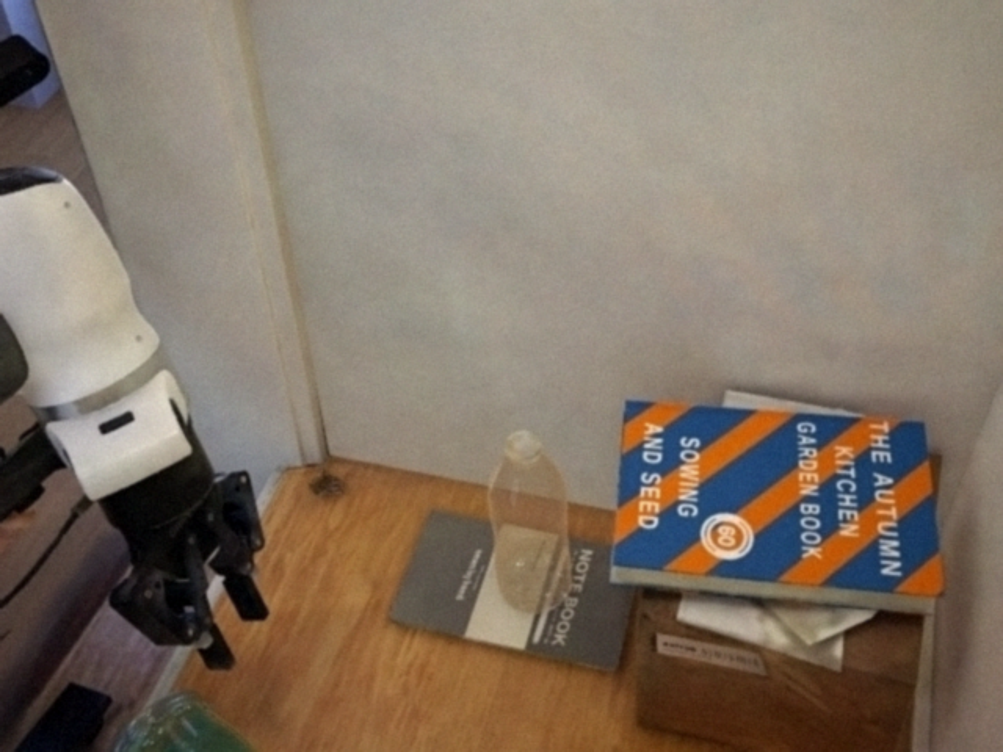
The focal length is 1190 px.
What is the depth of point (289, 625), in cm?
107.2
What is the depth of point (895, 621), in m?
0.869
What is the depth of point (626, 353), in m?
1.003
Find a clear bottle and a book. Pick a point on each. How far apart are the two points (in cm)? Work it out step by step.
Clear bottle: pixel (524, 544), depth ≈ 99.1 cm
Book: pixel (779, 505), depth ≈ 87.9 cm
Offset in the image plane ≈ 19.3 cm
Depth offset = 99.1 - 87.9 = 11.2 cm
Distance = √(offset in the image plane² + depth offset²) = √(19.3² + 11.2²) = 22.3 cm
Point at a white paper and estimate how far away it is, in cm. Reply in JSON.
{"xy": [732, 618], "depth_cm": 86.9}
